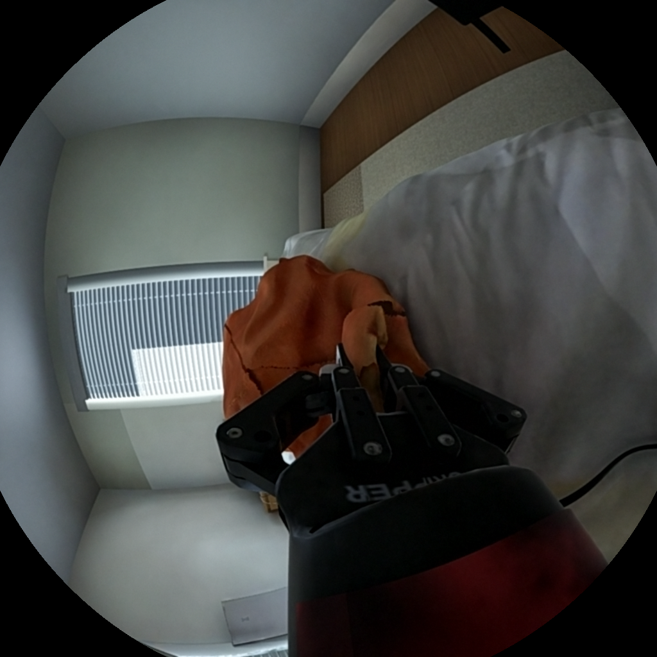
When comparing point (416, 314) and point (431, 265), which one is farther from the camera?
point (416, 314)

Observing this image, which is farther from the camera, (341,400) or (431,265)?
(431,265)

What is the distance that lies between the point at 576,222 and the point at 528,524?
0.457 ft

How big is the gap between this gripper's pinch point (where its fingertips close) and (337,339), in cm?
9.2

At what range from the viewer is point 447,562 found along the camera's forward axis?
22 mm

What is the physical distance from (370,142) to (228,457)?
1719 millimetres

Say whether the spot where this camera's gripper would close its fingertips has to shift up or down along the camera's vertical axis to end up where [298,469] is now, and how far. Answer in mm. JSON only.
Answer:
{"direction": "down", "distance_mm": 23}

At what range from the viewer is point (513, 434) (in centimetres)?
8.1

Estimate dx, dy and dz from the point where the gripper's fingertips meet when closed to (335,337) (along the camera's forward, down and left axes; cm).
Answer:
(9.2, -1.0, 1.1)

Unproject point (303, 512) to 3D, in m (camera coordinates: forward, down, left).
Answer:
(0.053, 0.048, 0.006)

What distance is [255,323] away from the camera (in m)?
0.245

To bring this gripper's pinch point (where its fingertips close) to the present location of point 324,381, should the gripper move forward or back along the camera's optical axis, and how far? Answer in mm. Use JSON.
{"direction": "back", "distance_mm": 47}

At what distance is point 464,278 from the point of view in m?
0.157

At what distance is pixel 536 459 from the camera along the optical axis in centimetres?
10.2

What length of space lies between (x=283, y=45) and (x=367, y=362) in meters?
1.949

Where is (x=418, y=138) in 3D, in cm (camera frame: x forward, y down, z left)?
(91.6, -90.7, -43.1)

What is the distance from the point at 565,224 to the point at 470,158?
0.323 ft

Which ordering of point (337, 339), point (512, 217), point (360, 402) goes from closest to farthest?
point (360, 402)
point (512, 217)
point (337, 339)

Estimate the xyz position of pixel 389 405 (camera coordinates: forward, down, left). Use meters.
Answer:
(0.129, 0.041, -0.033)

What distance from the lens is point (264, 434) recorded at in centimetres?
8.1

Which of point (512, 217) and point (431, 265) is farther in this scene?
point (431, 265)

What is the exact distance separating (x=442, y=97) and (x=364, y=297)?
4.076 feet

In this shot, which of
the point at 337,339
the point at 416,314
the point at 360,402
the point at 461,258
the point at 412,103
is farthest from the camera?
the point at 412,103

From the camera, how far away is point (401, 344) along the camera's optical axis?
0.633ft

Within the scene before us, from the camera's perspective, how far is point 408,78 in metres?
0.838

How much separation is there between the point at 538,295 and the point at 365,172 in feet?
5.165

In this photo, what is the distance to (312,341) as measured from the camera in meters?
0.257
